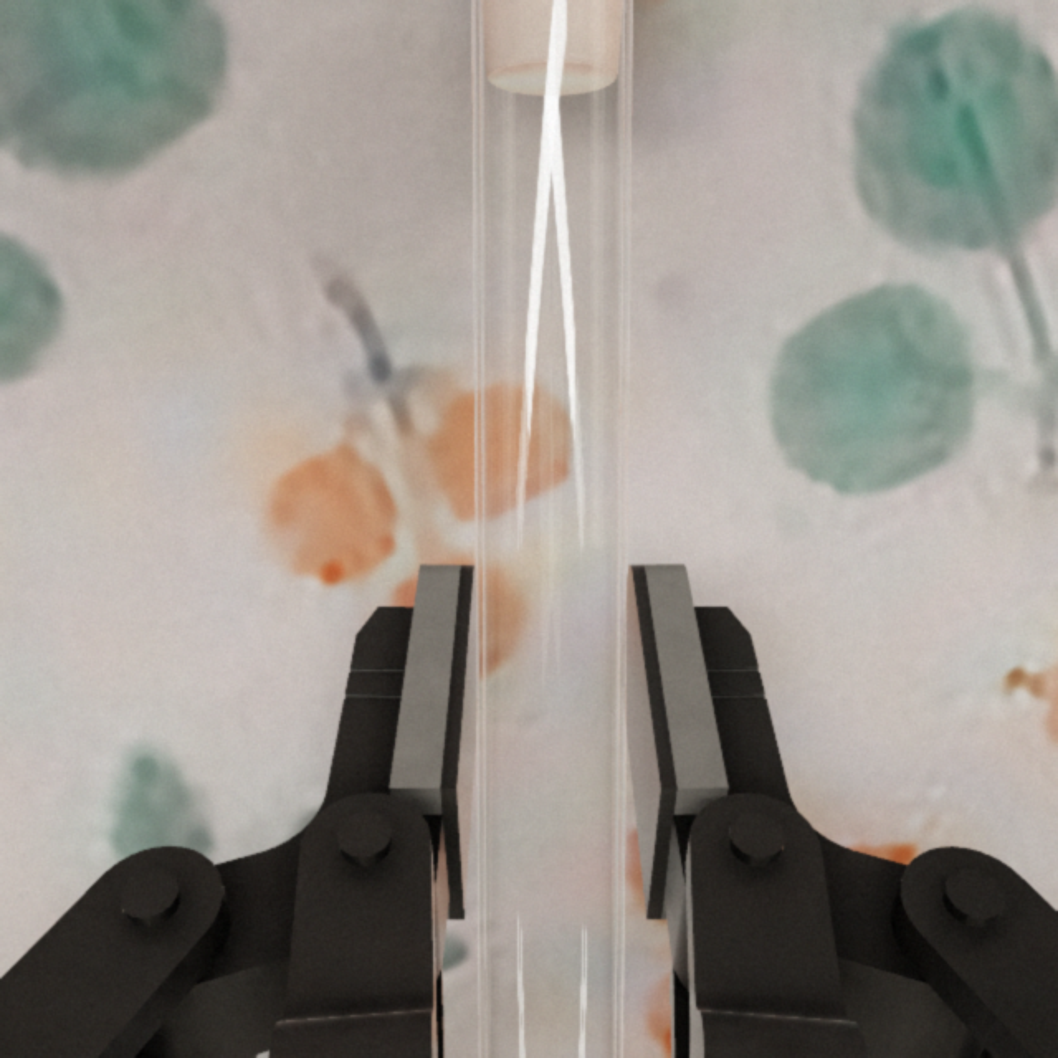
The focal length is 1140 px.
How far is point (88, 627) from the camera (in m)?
0.174
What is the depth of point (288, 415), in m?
0.170
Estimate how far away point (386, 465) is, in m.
0.172
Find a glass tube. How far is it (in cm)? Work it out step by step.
Pixel: (556, 450)
Edges: (476, 529), (627, 529)
Apparent size = 627 - 476 = 151 px
Actual size ≈ 1.9 cm
Depth = focal length · actual size / apparent size = 1140 · 1.9 / 151 = 14.3 cm
